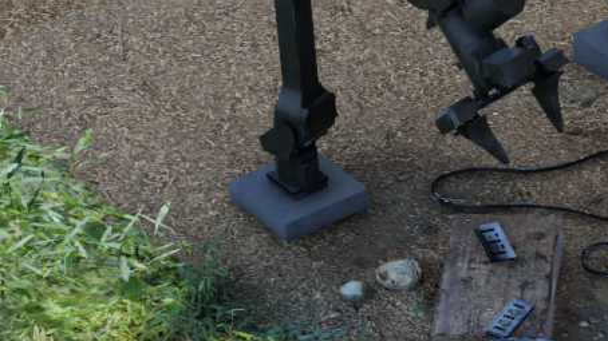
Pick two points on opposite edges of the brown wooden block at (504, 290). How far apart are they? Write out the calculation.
Actual size: about 15.0 cm
Edges: (440, 287), (554, 293)
Size in the image = sqrt((554 - 440)^2 + (293 - 287)^2) = 114 px
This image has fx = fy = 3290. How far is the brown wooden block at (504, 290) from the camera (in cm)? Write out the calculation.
Distance from the camera = focal length * actual size / size in the image = 3290 * 15.0 / 114 = 432.9 cm
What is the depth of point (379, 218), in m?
4.607
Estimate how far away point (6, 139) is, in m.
4.694
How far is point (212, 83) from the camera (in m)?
4.887
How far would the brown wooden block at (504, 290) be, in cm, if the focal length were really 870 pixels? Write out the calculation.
Distance from the camera = focal length * actual size / size in the image = 870 * 15.0 / 114 = 114.5 cm
